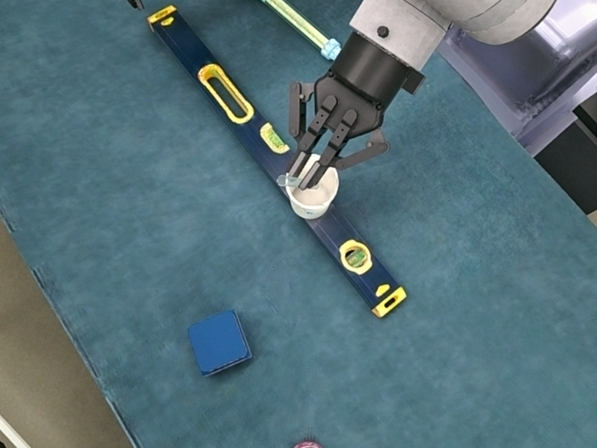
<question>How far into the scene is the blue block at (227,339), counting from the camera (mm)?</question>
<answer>About 644 millimeters.</answer>
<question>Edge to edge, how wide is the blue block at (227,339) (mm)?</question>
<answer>About 64 millimeters.</answer>
